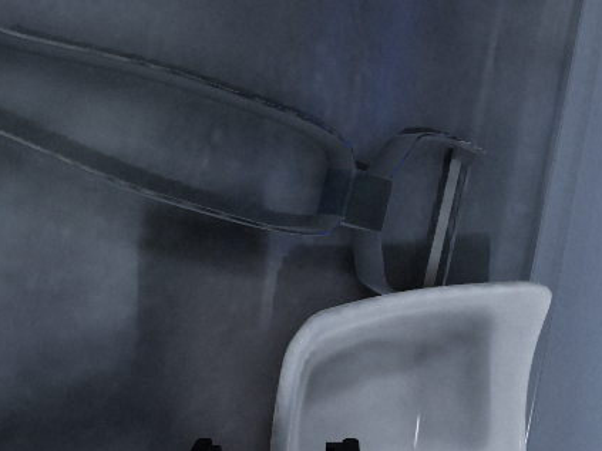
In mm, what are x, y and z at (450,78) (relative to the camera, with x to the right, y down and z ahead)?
(49, -48, 178)

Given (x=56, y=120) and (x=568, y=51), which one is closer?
(x=56, y=120)

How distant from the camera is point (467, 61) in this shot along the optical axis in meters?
0.181

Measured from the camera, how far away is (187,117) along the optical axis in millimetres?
138

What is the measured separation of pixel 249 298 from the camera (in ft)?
0.493

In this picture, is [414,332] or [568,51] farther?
[568,51]

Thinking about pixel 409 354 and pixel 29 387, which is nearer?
pixel 29 387

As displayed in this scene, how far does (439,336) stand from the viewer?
0.164 meters

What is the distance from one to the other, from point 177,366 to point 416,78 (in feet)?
0.355

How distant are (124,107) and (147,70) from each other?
0.54 inches

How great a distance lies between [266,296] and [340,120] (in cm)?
5.4

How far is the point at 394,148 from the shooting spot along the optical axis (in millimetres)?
160

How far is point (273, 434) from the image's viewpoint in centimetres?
11.9

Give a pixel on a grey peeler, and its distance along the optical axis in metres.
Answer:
(369,202), 0.149 metres

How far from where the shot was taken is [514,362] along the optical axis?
157 mm

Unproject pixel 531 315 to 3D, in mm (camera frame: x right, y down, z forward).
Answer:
(65, 25, 152)

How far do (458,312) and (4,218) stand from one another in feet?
0.373

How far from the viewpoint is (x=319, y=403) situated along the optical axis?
0.156 m
